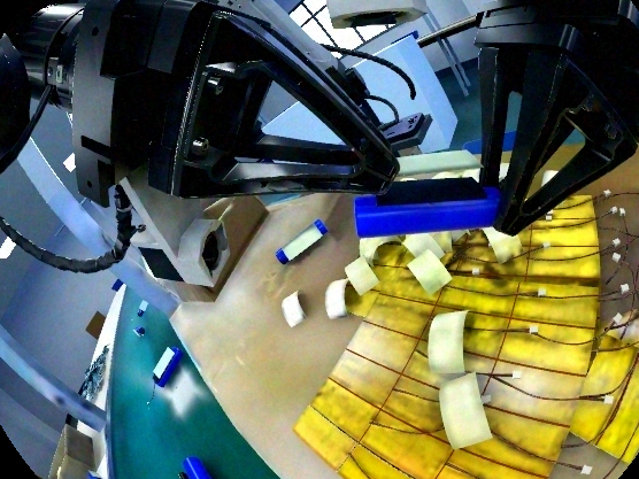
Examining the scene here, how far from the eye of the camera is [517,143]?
0.234 feet

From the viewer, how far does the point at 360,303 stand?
0.195 meters

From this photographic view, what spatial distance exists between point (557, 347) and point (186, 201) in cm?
20.2

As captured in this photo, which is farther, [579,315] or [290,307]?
[290,307]

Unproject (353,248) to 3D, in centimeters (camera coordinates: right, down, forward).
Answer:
(3.3, 0.9, 25.5)

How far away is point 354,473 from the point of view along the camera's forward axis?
99 millimetres

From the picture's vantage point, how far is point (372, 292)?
0.195 m

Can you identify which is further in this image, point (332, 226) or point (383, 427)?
point (332, 226)

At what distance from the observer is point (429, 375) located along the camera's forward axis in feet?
0.391

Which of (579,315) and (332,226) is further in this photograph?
(332,226)

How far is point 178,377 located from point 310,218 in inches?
11.93

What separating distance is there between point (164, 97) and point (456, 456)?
0.180 m

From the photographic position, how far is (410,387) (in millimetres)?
121

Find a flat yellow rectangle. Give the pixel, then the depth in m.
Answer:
(371, 468), 0.097 m

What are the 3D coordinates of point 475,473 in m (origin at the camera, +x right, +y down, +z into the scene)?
(0.066, 0.103, 0.066)

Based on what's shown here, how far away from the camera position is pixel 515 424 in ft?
0.233

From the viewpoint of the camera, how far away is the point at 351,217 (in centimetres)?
30.1

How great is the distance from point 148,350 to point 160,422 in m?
0.256
